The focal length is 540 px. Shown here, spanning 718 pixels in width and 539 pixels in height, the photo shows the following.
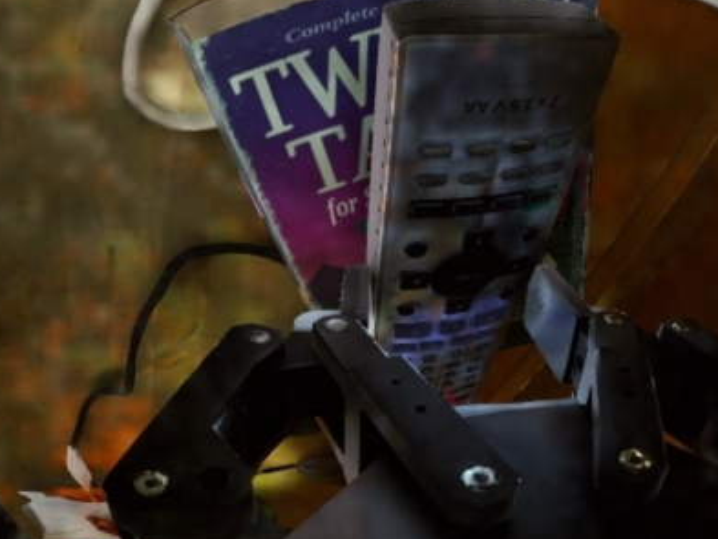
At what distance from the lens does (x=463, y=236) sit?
5.46 inches

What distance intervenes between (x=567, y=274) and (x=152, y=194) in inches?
7.09

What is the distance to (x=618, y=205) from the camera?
0.301 m

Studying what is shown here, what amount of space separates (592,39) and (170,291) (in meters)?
0.243

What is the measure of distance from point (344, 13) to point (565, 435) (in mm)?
101

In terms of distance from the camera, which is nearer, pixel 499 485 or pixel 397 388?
pixel 499 485

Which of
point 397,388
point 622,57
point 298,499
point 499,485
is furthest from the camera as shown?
point 298,499

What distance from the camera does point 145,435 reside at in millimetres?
85

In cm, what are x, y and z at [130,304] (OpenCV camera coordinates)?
(-12.5, 2.1, 28.1)

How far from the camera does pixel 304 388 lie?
0.126 metres

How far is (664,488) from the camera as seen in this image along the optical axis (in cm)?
7.5

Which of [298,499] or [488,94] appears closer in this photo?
[488,94]

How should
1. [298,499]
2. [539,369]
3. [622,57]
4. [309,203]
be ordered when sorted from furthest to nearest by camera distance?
[298,499] → [539,369] → [622,57] → [309,203]

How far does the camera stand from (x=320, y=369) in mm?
121

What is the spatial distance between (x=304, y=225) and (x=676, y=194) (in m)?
0.236

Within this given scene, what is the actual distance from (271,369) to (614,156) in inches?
9.34

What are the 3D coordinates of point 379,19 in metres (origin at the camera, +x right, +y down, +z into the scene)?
(0.004, -0.058, 0.117)

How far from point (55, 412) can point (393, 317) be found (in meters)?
0.313

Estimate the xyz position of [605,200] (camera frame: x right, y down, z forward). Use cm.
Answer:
(14.5, -3.9, 29.5)

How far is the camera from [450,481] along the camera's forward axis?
7.2 cm

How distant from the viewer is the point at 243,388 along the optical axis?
103 millimetres

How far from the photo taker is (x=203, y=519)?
73 mm

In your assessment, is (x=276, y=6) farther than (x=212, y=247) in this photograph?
No
